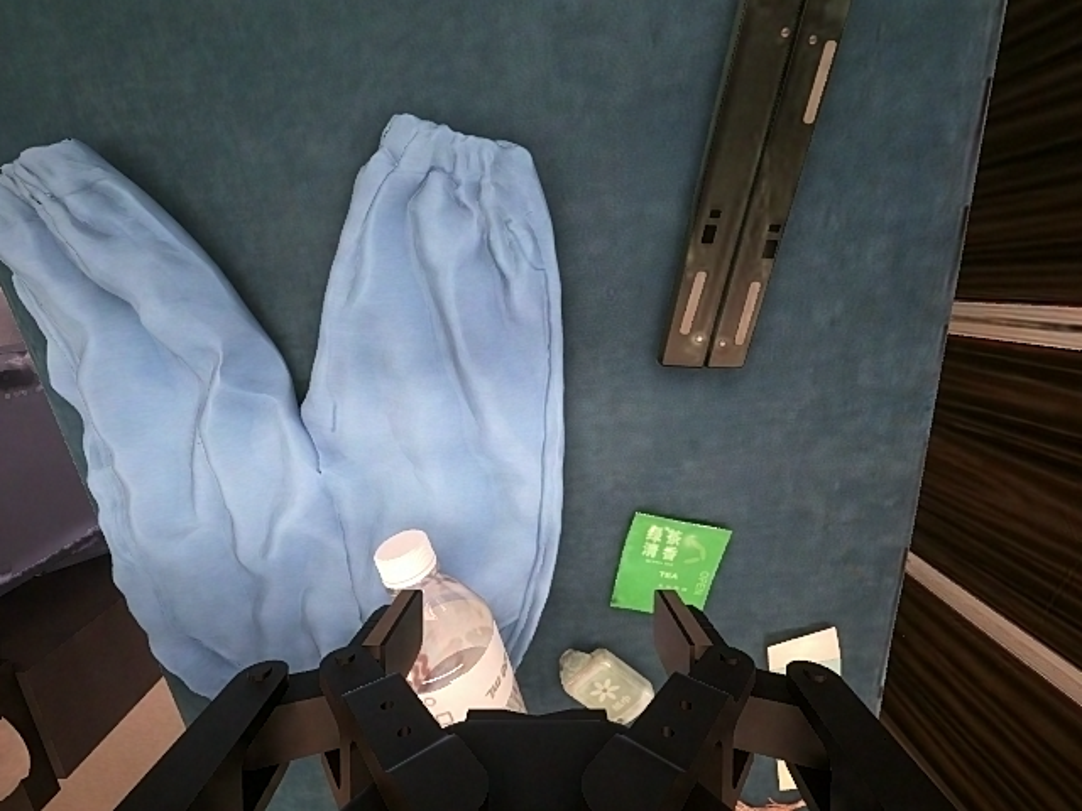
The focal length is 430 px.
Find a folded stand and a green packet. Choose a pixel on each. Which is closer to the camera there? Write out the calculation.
Folded stand: pixel (761, 51), depth ≈ 26.0 cm
Green packet: pixel (683, 553), depth ≈ 36.5 cm
Compare the depths: 26.0 < 36.5
Closer to the camera: folded stand
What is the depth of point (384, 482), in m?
0.333
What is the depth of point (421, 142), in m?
0.251
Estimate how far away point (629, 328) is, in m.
0.321
